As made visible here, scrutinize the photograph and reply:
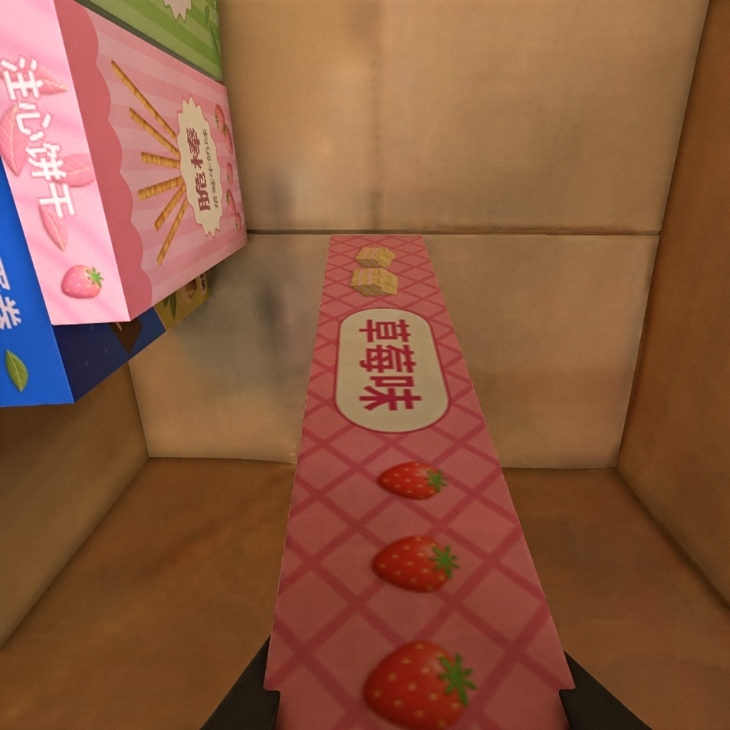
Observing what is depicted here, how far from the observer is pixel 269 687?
2.45 inches

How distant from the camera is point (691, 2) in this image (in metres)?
0.248

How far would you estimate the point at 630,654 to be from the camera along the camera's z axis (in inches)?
8.42

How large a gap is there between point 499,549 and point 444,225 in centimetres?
23.7

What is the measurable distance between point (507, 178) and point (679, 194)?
0.304 feet

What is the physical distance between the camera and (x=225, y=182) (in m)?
0.251

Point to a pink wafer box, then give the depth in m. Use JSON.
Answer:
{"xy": [391, 648], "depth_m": 0.066}

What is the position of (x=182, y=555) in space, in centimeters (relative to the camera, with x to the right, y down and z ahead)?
(-9.6, 10.0, 26.1)

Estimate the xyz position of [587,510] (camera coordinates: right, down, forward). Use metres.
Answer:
(0.137, 0.090, 0.305)

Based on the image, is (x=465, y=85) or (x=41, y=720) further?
(x=465, y=85)

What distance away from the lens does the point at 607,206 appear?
0.932 feet

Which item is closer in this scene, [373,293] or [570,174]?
[373,293]

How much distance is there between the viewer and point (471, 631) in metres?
0.068

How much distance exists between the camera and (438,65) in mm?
259

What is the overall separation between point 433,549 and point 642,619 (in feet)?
0.690

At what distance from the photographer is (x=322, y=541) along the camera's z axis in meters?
0.081

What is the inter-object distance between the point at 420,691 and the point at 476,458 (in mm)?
44

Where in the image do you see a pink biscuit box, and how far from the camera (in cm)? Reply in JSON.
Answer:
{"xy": [79, 100], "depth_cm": 12.4}

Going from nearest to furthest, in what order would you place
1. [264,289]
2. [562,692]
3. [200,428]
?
[562,692] → [264,289] → [200,428]
